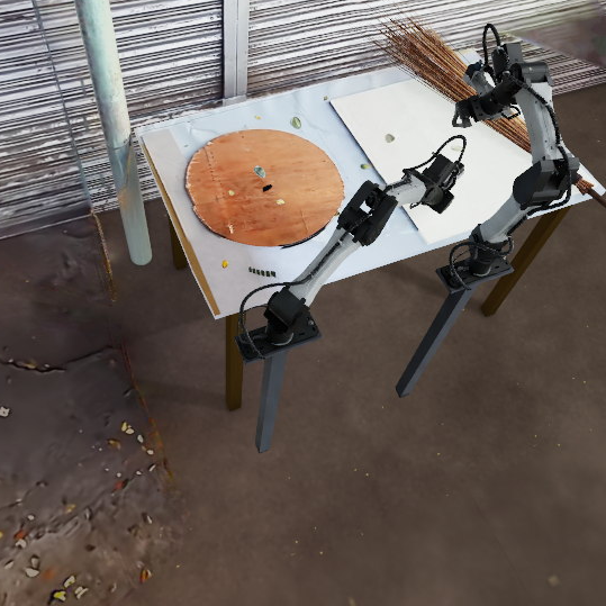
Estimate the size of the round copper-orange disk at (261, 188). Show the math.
Actual size ≈ 48.2 cm
Edges: (186, 188), (346, 188)
Size in the image = 346 - 186 = 160 px
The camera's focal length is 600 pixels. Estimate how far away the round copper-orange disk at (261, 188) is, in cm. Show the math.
Distance = focal length × actual size / size in the image = 600 × 48.2 / 160 = 180.8 cm
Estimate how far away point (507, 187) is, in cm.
188.1
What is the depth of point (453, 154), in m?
1.947
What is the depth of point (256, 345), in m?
1.493
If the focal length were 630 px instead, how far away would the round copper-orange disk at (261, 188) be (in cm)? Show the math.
Distance = focal length × actual size / size in the image = 630 × 48.2 / 160 = 189.8 cm
